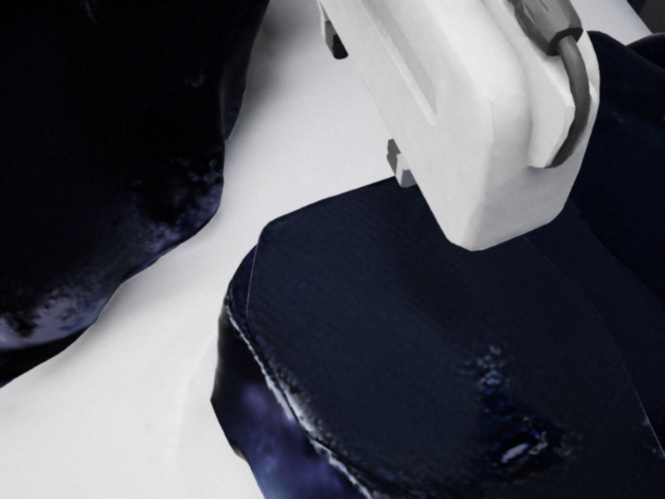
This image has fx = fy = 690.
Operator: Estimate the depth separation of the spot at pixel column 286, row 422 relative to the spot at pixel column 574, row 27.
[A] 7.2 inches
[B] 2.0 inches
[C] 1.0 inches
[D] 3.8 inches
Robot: [A]
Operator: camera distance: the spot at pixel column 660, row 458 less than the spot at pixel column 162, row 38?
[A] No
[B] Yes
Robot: [B]
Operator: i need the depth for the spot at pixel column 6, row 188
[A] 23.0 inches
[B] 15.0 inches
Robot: [B]
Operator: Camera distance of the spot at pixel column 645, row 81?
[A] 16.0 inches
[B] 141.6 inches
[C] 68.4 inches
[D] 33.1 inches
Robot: [A]
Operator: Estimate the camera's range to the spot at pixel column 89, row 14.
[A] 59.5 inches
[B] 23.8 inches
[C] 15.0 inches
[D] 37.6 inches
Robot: [C]
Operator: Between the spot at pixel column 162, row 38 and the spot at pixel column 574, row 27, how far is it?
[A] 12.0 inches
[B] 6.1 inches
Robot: [A]
